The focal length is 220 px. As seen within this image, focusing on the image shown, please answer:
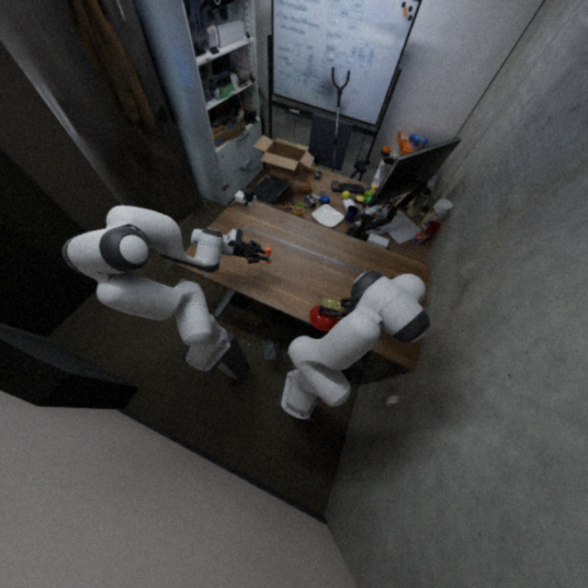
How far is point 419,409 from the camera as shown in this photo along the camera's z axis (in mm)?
975

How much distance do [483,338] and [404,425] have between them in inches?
21.35

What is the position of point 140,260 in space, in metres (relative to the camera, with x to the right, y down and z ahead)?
(-0.373, -0.081, 0.530)

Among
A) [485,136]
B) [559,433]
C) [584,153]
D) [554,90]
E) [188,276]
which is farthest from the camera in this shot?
[188,276]

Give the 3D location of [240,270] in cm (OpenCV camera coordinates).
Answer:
(-32.9, -14.3, 134.0)

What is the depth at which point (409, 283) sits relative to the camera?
0.605 m

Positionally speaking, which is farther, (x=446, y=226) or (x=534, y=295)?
(x=446, y=226)

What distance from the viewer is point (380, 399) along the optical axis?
54.74 inches

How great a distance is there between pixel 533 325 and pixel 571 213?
1.211 ft

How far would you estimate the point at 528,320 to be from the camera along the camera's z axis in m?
0.653

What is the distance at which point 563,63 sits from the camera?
1013mm

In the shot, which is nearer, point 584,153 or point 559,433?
point 559,433

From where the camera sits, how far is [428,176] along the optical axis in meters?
1.650

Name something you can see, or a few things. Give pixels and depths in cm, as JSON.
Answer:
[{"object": "white canister", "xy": [441, 207], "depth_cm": 155.1}, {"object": "black monitor", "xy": [398, 182], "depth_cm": 146.8}, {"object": "open cardboard box", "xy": [288, 155], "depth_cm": 198.9}, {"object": "white plate", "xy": [328, 220], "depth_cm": 168.4}]

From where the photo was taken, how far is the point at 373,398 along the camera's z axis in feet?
4.942

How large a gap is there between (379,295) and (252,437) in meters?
1.635

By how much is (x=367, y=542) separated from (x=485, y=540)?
2.122 feet

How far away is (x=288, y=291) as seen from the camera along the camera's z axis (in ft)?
4.246
